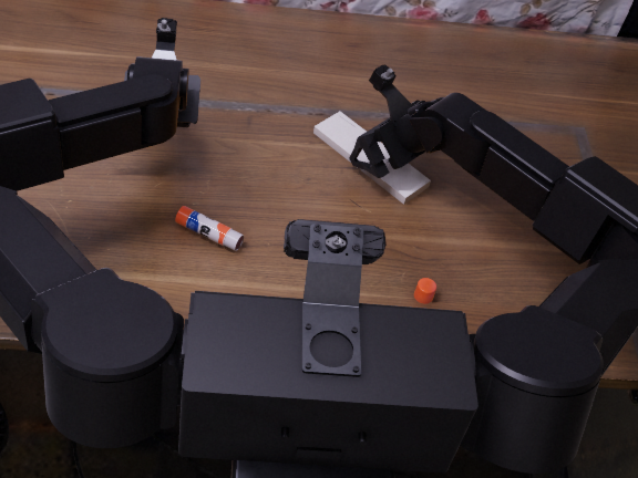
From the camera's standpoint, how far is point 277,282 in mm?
1366

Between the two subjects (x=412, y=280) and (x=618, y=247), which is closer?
(x=618, y=247)

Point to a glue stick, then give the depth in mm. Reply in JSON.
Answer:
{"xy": [222, 231], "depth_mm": 1379}

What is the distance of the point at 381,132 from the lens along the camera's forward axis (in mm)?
1421

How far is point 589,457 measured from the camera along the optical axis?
210.9cm

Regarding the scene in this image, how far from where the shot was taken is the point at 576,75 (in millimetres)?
1750

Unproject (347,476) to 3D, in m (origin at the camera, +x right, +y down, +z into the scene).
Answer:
(0.027, 0.225, 0.954)

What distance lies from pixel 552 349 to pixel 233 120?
2.524 ft

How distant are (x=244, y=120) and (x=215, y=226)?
252 millimetres

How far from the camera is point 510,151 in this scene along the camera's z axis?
129.8 centimetres

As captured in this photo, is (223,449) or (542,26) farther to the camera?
(542,26)

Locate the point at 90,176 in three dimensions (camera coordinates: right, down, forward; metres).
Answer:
(-0.331, -0.090, 1.449)

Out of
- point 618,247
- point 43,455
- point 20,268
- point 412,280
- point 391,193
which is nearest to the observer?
point 20,268

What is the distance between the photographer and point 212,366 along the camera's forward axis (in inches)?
34.54

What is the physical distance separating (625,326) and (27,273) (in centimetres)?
61.5

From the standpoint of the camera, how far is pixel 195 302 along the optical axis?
920mm

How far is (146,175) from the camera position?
146.4 cm

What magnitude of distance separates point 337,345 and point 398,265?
0.518 meters
